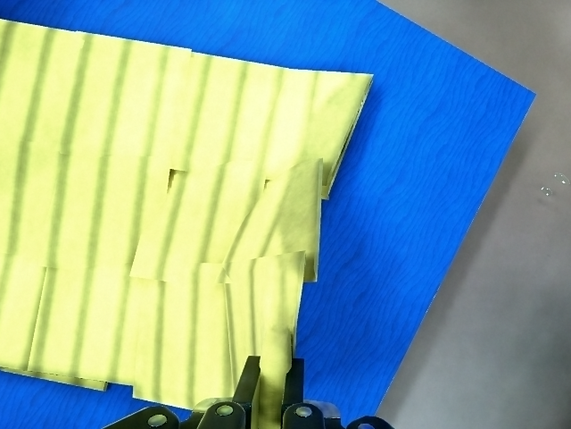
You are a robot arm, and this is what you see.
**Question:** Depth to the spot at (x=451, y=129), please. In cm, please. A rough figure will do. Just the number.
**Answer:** 27

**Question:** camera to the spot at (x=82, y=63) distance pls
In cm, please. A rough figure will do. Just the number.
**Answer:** 25

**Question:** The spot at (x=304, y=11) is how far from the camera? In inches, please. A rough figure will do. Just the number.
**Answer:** 11

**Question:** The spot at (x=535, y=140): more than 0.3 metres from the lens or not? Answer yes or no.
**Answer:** Yes.

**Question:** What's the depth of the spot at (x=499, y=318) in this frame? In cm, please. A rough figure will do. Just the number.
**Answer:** 36

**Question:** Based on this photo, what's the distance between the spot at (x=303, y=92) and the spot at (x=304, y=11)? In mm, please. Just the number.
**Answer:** 73

